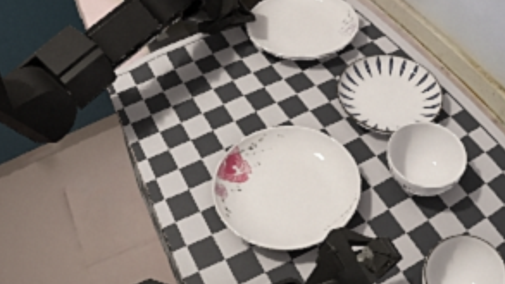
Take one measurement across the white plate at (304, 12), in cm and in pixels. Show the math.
Physical size ~ 21.5 cm
Opposite edges: (246, 24), (358, 24)
Size in pixels = 358 - 246 = 112 px
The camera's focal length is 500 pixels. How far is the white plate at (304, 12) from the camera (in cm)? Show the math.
Depth = focal length * physical size / size in pixels = 500 * 21.5 / 112 = 96.0 cm
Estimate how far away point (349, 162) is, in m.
0.68
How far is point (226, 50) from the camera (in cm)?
93.4
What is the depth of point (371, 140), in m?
0.73
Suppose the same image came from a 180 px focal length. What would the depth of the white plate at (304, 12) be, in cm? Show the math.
Depth = focal length * physical size / size in pixels = 180 * 21.5 / 112 = 34.6 cm
